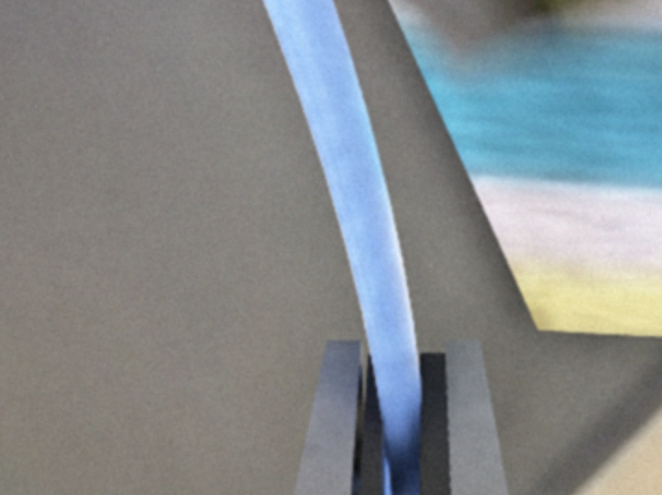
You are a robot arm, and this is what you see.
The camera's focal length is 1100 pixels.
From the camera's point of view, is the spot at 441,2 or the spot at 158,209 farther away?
The spot at 158,209

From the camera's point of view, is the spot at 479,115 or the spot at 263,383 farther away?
The spot at 263,383

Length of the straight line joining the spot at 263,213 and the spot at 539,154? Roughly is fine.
4 cm

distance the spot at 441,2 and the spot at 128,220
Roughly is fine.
6 cm

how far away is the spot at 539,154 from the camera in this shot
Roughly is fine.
15 cm

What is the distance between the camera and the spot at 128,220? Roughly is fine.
16 cm

